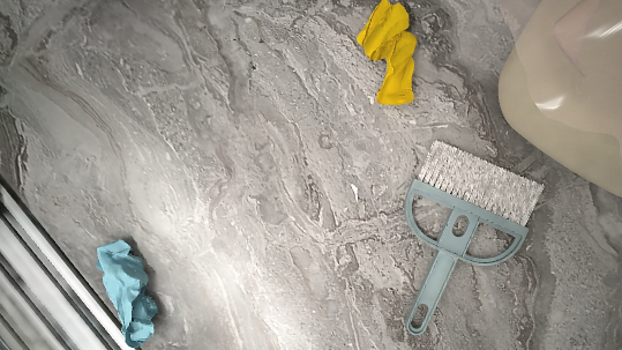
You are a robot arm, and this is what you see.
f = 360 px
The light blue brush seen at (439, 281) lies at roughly 302 millimetres from the camera.
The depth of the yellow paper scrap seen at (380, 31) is 296 millimetres.
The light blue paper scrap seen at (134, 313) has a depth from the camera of 309 millimetres.
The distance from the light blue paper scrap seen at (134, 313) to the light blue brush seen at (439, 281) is 261 millimetres.
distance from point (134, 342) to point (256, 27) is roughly 286 millimetres
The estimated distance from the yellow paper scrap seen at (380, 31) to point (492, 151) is 139 millimetres.
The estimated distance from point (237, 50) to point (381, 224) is 196 millimetres.
